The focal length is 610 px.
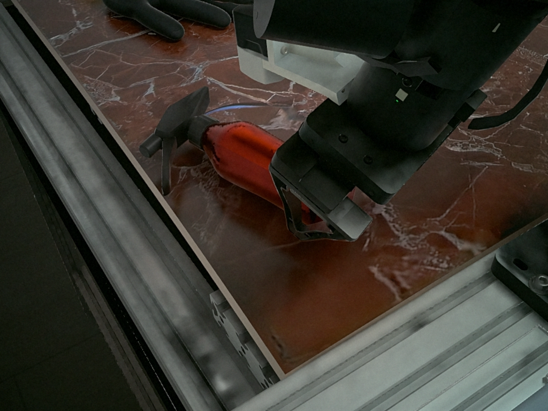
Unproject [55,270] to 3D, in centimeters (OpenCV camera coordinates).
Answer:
(-50.1, 14.9, 140.9)

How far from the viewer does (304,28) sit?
25.6 centimetres

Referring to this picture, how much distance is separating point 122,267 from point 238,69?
23.0 cm

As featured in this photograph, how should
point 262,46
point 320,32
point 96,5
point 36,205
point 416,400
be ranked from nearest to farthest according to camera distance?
1. point 320,32
2. point 416,400
3. point 262,46
4. point 96,5
5. point 36,205

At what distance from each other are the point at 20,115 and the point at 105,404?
72.1cm

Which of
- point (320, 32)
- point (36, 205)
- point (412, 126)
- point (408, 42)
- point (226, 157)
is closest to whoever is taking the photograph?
point (320, 32)

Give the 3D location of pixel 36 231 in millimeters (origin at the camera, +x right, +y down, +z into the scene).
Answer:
(-581, 63, 1498)

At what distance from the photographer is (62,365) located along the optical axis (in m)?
1.235

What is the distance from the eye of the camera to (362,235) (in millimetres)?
443

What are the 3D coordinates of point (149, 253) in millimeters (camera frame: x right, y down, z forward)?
(-101, 39, 498)

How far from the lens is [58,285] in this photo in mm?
1379

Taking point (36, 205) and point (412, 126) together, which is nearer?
point (412, 126)

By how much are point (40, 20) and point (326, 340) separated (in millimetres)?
507

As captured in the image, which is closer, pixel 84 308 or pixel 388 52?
pixel 388 52

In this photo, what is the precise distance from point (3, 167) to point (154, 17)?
3.954 feet

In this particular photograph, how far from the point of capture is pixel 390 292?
0.407 metres

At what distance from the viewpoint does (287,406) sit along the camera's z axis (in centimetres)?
36.2

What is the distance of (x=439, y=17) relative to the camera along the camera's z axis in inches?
10.61

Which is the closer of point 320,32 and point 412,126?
point 320,32

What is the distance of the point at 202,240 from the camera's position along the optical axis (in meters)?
0.445

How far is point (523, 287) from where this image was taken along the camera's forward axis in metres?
0.390

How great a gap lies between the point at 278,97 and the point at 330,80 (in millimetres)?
218

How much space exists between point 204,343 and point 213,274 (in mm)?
50
